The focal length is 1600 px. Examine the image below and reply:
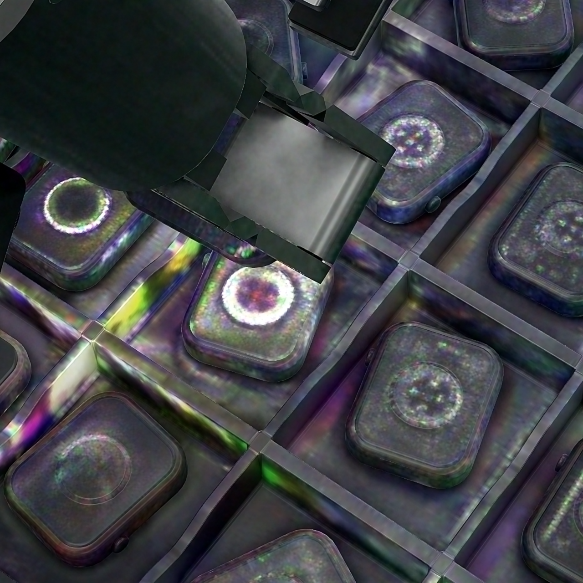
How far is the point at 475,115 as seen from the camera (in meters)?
0.540

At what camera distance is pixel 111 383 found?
49.3 centimetres

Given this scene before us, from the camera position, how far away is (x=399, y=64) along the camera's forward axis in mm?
552

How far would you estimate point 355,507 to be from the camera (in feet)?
1.486

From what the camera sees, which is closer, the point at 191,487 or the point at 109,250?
the point at 191,487

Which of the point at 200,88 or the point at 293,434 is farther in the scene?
the point at 293,434

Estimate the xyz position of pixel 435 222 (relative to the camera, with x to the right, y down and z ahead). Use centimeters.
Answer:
(4.5, -2.1, 50.0)

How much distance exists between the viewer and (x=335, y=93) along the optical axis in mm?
541

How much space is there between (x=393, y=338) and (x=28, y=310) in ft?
0.375

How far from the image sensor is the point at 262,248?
12.16 inches

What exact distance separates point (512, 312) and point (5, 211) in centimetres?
24.2

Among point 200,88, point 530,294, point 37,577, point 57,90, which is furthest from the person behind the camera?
point 530,294

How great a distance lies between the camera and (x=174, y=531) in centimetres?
46.8

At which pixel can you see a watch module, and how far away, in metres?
[103, 500], 0.461 metres

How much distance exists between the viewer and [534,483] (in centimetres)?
47.2

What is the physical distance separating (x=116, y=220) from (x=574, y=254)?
145 mm

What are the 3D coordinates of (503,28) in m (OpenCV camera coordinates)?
(0.072, -0.090, 0.545)

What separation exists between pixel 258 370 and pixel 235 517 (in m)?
0.045
